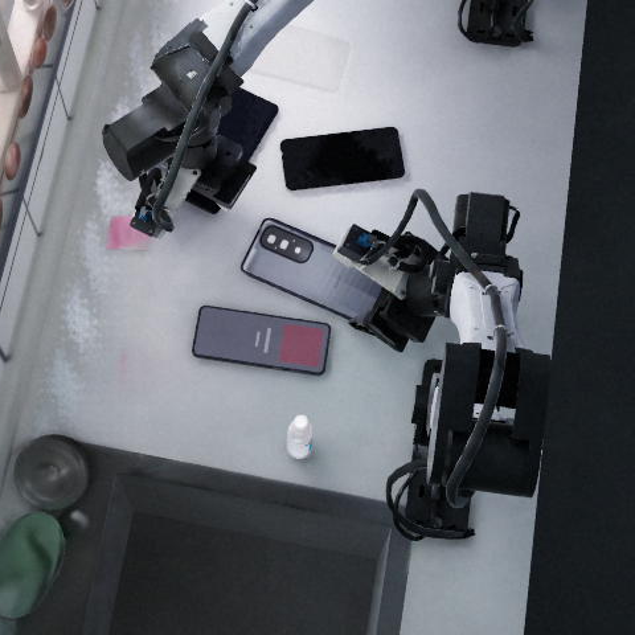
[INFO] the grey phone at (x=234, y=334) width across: 0.2 ft.
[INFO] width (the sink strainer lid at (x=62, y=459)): 0.3 ft.
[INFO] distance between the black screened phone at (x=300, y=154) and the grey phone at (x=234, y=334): 0.8 ft.
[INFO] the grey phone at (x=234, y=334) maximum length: 0.5 ft.
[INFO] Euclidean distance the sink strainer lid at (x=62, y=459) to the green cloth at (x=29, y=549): 0.4 ft.
